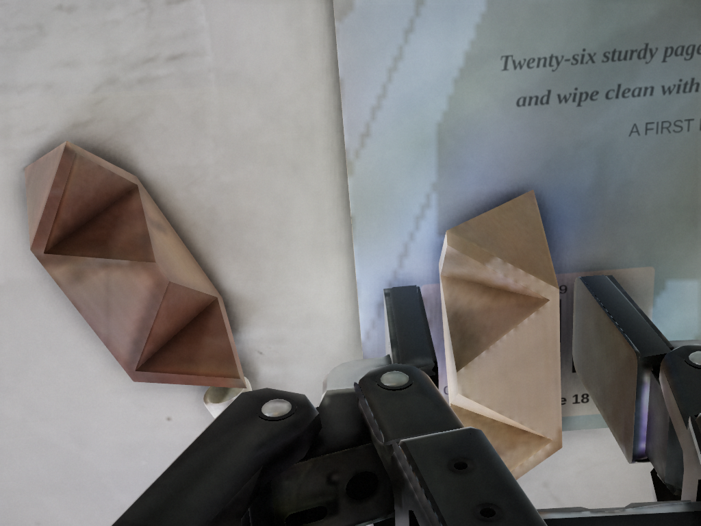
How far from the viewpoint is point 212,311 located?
0.19 meters

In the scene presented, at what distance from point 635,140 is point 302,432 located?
0.10 meters

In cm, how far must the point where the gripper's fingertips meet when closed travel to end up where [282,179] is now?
5.7

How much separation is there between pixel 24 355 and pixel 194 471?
0.364ft

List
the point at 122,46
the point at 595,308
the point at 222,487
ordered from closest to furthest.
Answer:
the point at 222,487
the point at 595,308
the point at 122,46

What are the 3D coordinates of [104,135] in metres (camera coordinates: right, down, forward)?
(-0.055, -0.028, 0.180)

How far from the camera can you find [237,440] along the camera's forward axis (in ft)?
0.37

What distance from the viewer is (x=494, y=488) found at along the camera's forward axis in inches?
3.59

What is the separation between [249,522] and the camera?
12.8 centimetres

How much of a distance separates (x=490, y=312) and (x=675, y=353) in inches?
1.65

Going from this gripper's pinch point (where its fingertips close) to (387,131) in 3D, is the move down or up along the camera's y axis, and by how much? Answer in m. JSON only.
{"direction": "up", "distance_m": 0.039}

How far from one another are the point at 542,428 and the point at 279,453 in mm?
73

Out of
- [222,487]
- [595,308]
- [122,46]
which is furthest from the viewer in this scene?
[122,46]

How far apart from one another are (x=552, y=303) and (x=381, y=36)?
0.06 meters

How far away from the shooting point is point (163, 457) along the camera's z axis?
0.21 m

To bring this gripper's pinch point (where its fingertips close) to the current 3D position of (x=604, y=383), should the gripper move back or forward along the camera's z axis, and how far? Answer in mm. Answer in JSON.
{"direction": "back", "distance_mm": 19}

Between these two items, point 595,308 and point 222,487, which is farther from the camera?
point 595,308

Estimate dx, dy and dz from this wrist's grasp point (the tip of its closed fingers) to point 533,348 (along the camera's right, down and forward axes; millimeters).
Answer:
(5, 4, -13)

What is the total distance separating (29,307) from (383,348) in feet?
0.28

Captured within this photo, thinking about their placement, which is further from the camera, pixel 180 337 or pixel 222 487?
pixel 180 337

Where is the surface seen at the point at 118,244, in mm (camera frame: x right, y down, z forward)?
(-49, -4, 170)

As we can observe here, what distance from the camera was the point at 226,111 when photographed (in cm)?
17.9

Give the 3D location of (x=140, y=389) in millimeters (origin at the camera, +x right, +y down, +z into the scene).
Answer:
(-53, 32, 203)

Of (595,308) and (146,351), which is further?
(146,351)

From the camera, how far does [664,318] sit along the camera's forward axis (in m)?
0.18

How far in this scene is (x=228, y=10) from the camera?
0.562 ft

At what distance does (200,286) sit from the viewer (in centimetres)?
18.5
